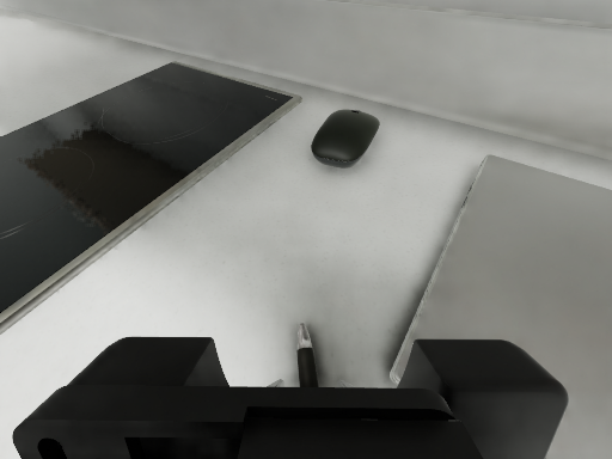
From the fingertips, the distance to the black computer mouse at (x=344, y=140) comes to 216 mm.
To aim the arm at the surface at (x=350, y=142), jog it 41 mm to the right and 139 mm up.
Measured sideways from the fingers, the position of the surface at (x=571, y=246) is 187 mm to the right.
Compared with the jaws, the surface at (x=210, y=316) is off to the left.
In the pointing direction, the distance still to close between the jaws and the surface at (x=571, y=246) is 58 mm.
The surface at (x=350, y=142) has a depth from the camera of 249 mm.
